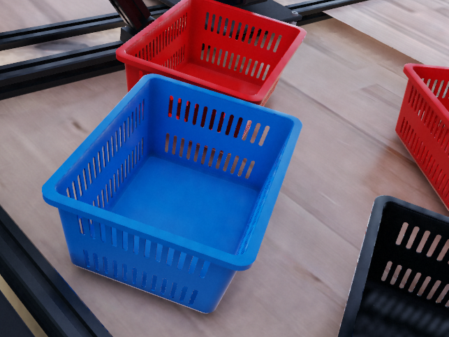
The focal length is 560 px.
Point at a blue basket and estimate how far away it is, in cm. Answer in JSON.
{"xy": [167, 234], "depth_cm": 27.5}
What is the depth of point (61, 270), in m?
0.330
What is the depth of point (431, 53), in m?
0.625
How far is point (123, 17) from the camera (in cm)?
50.0
